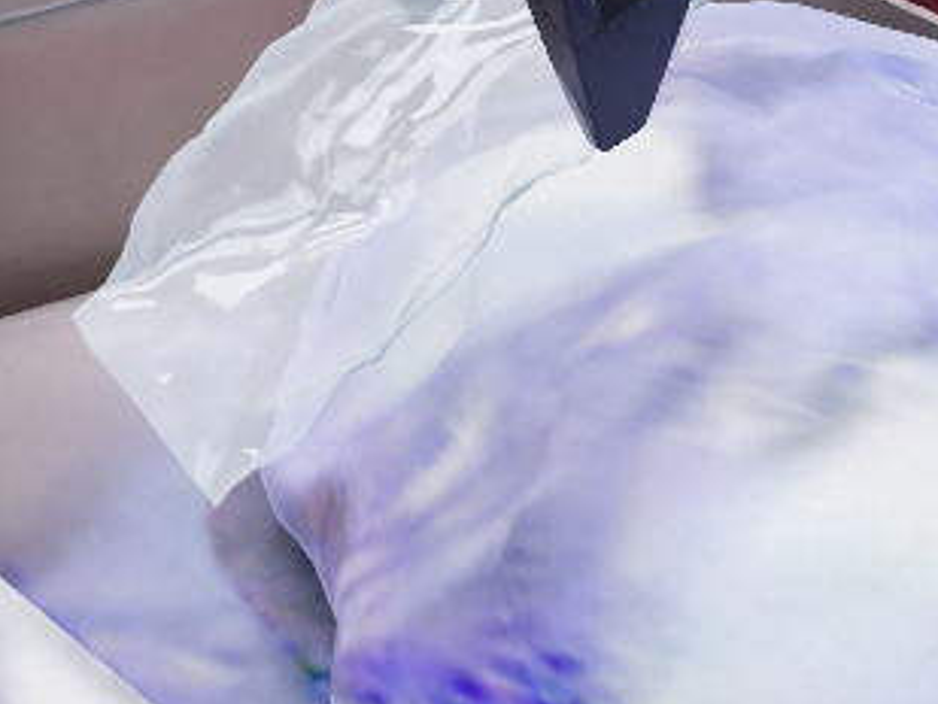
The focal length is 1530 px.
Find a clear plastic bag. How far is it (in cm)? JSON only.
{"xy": [326, 174], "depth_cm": 27.3}
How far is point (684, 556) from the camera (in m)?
0.31
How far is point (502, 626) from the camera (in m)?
0.33
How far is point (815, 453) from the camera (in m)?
0.31
